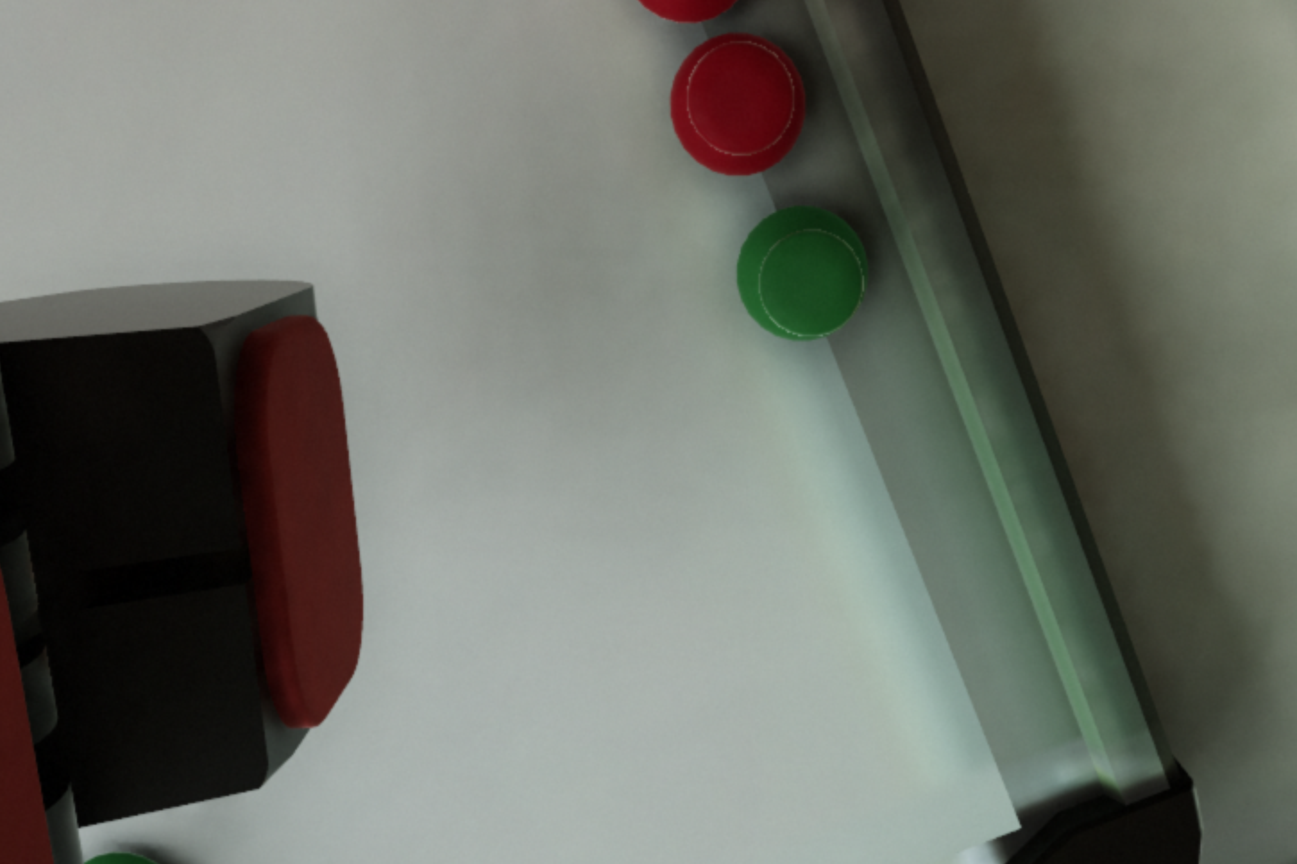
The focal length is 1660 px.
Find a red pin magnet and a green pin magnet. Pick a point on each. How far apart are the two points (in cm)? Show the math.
Red pin magnet: pixel (714, 95), depth ≈ 17.2 cm
Green pin magnet: pixel (818, 251), depth ≈ 17.7 cm
Offset in the image plane ≈ 1.8 cm
Depth offset = 17.7 − 17.2 = 0.5 cm
Total distance = √(offset in the image plane² + depth offset²) = √(1.8² + 0.5²) = 1.9 cm
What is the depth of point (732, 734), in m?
0.215
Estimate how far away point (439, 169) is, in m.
0.194
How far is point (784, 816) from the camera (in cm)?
21.8
